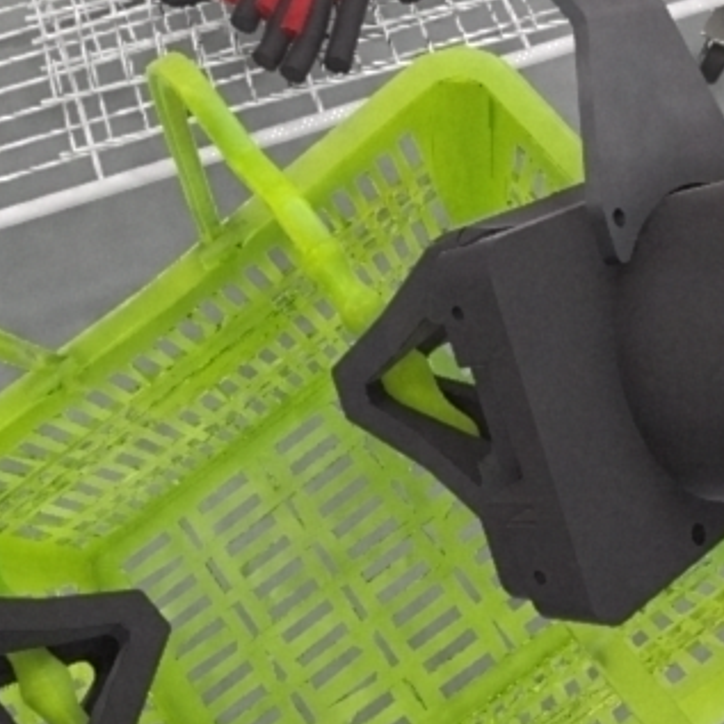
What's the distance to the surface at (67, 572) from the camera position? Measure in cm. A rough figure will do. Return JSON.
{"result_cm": 58}
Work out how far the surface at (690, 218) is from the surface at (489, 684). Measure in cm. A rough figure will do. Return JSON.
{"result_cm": 42}
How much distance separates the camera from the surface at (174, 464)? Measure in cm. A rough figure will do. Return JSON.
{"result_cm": 56}
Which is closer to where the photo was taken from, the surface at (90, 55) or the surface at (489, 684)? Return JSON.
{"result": "surface at (489, 684)"}
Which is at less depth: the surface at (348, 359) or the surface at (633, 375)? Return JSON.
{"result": "surface at (633, 375)"}
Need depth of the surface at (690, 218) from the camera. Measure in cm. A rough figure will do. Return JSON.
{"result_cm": 18}
